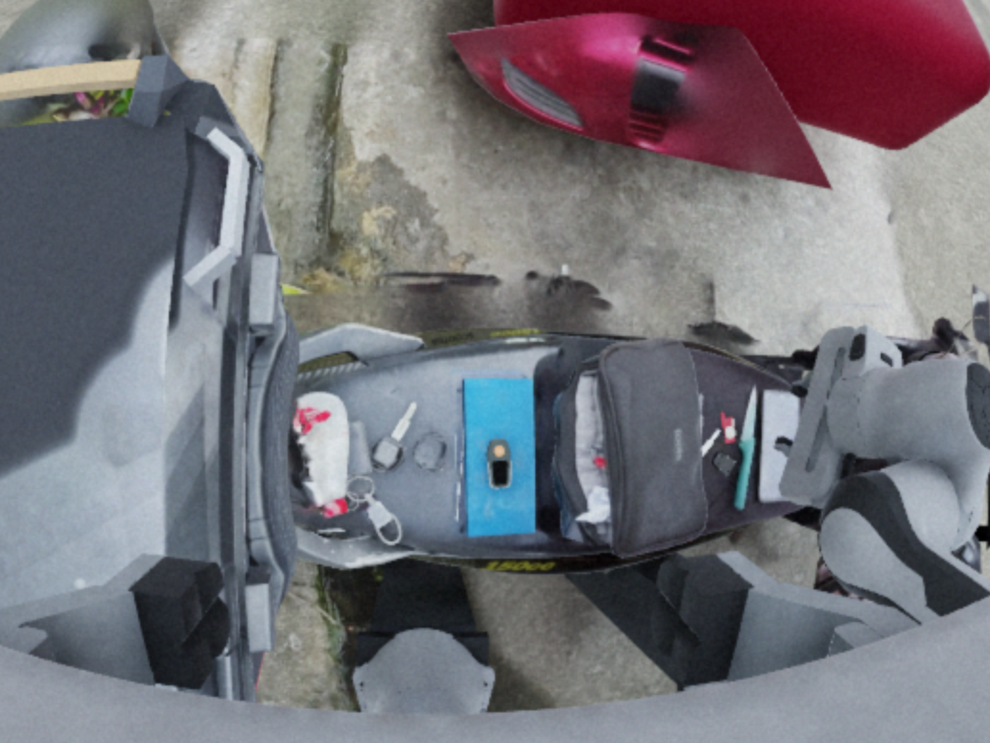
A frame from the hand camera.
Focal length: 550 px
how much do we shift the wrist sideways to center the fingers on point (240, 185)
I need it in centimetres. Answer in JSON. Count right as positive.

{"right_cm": -10.1}

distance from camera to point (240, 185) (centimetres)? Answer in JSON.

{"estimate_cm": 25.5}

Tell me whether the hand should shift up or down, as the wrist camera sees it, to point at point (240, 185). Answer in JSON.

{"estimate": "up"}

